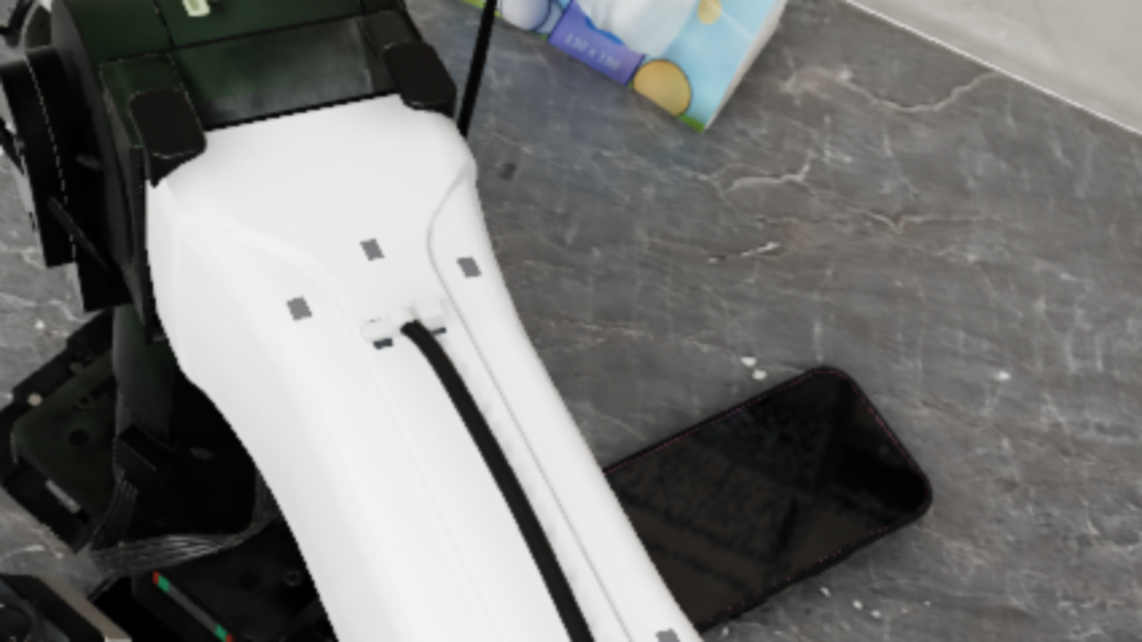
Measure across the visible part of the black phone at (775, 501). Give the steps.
Actual span ≈ 7.0 cm
Endpoints: (729, 413), (810, 566)
Apparent span = sqrt((810 - 729)^2 + (566 - 413)^2) = 173 px
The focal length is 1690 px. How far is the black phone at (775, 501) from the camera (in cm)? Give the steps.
Depth = focal length * actual span / apparent span = 1690 * 7.0 / 173 = 68.4 cm
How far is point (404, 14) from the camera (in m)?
0.350
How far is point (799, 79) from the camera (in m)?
0.765
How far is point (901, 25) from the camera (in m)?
0.808
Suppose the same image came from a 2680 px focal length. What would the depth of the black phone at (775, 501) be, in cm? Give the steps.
Depth = focal length * actual span / apparent span = 2680 * 7.0 / 173 = 108.4 cm
